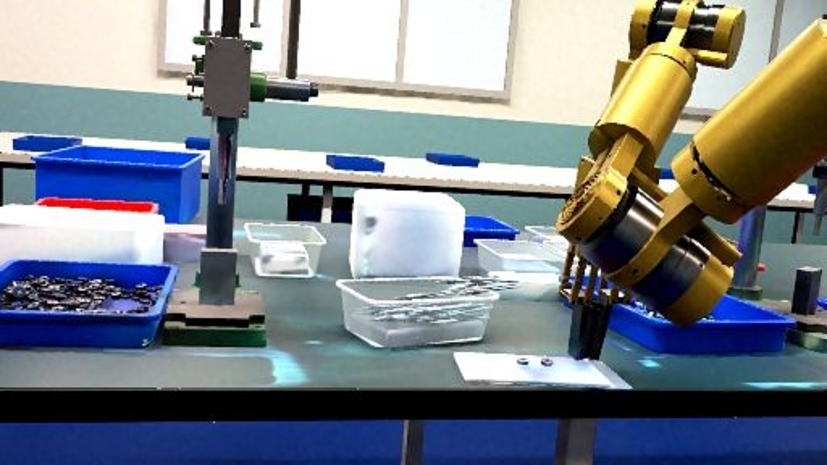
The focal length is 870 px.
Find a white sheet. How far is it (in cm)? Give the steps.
Location: (582, 370)
Edges: (458, 367), (616, 375)
Size in the image = √((616 - 458)² + (375 - 367)²) = 158 px
Actual size ≈ 19.1 cm
Depth = focal length · actual size / size in the image = 870 · 19.1 / 158 = 105.2 cm
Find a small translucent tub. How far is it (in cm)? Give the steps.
Location: (268, 247)
Edges: (250, 249), (319, 252)
Size in the image = √((319 - 250)² + (252 - 249)²) = 69 px
Actual size ≈ 11.1 cm
Depth = focal length · actual size / size in the image = 870 · 11.1 / 69 = 140.0 cm
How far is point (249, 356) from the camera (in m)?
0.995
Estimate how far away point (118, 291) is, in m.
1.198
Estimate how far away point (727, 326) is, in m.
1.155
